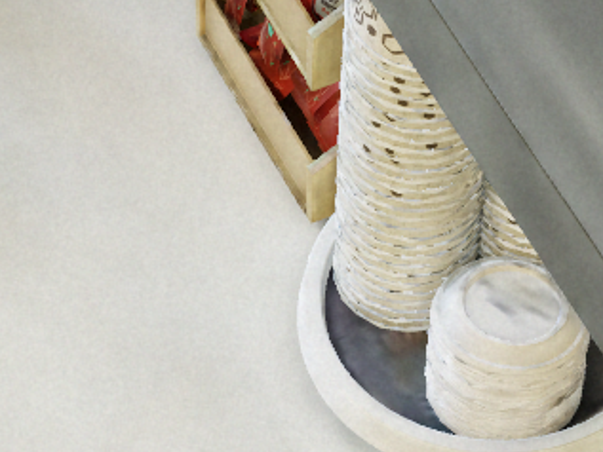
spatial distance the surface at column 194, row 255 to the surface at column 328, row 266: 0.09 m
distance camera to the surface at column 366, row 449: 2.47 m
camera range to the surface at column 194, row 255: 2.55 m
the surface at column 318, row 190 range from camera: 2.54 m
